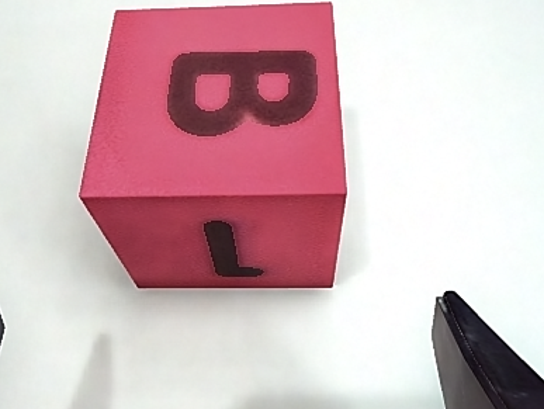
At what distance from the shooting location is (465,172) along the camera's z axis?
169mm

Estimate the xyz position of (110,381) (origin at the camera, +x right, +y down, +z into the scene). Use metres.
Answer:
(-0.039, 0.042, 0.145)

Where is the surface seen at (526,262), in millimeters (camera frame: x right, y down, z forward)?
(65, 14, 156)

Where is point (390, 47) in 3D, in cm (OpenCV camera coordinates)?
(3.8, -5.1, 19.1)

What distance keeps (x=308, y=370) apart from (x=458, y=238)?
0.053 meters

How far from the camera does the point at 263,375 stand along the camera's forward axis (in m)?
0.145

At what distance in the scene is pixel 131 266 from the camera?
14.2 cm

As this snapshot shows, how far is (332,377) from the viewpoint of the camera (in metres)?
0.144

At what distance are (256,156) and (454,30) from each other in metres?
0.112

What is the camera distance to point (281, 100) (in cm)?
12.0

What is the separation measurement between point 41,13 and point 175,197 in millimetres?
131

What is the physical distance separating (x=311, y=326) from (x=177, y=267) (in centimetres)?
3.6

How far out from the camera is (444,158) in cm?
17.1

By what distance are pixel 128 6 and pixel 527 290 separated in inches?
6.12

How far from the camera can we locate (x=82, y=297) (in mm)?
155

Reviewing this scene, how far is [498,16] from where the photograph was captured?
0.196 meters

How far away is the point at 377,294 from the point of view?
153mm

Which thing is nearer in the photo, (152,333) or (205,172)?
(205,172)

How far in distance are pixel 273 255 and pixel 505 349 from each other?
5.6 cm
